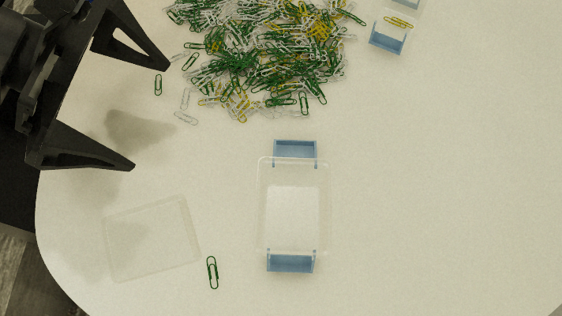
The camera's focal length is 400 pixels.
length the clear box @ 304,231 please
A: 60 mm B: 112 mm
B
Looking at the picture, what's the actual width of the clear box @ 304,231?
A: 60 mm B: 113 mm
A
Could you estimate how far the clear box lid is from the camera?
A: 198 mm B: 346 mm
B
